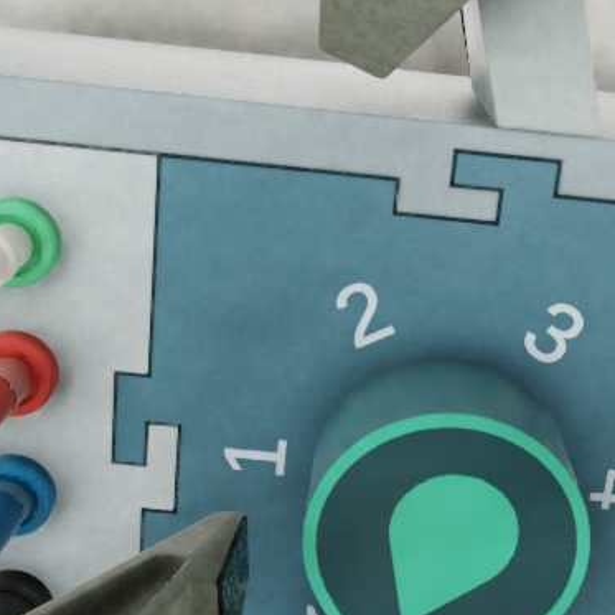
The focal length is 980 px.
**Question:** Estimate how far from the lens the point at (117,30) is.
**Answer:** About 22.8 centimeters from the camera.

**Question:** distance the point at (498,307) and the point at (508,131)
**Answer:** Just about 2.9 centimeters.

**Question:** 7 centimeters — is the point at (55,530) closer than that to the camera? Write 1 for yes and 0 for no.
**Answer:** 0

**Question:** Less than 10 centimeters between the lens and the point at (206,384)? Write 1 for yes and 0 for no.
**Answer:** 0

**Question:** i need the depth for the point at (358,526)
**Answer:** Approximately 14.9 centimeters.

